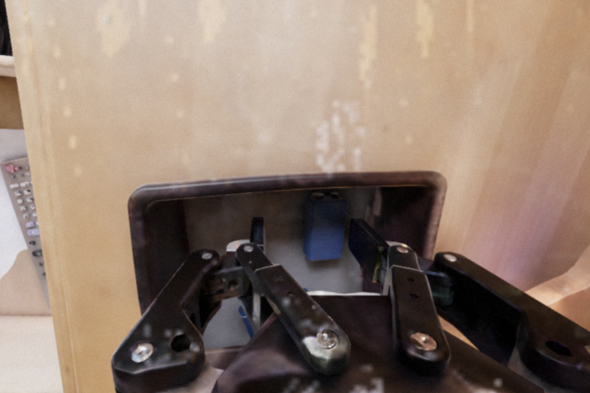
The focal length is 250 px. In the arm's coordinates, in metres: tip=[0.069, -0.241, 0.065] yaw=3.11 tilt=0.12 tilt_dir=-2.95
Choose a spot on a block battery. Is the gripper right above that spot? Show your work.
Block battery: at (321, 216)
Going straight down, the gripper lands at: (297, 216)
Error right in the image: about 0.013 m
Error up in the image: about 0.005 m
Image right, in the arm's axes = (cos(yaw), sin(yaw)) = (cos(3.11), sin(3.11)) = (-1.000, 0.032)
Image up, in the arm's axes = (-sin(yaw), cos(yaw)) = (-0.032, -1.000)
Move = error right * image right + error up * image up = 0.013 * (-1.000, 0.032) + 0.005 * (-0.032, -1.000) = (-0.013, -0.005) m
Goal = tip + move = (0.069, -0.241) + (-0.013, -0.005) = (0.056, -0.246) m
Distance to move = sqrt((-0.013)^2 + (-0.005)^2) = 0.014 m
Lined up (within 0.02 m)? 0.014 < 0.02, so yes
